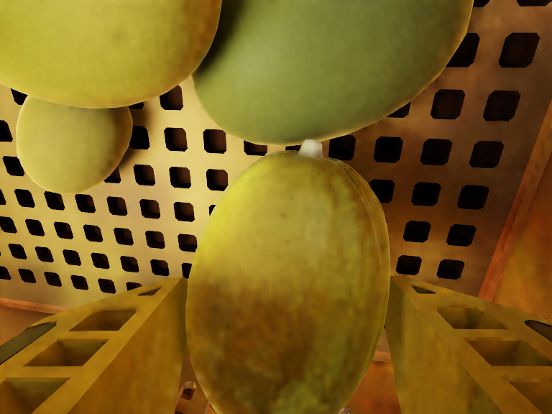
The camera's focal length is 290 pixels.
So which is further, pixel (160, 136) or the mango at (295, 292)? pixel (160, 136)
Let me know the depth of pixel (135, 192). Roughly is fine. around 15 cm
Give an estimate of the distance between pixel (135, 192) and the mango at (295, 292). Roughly is fine. around 12 cm
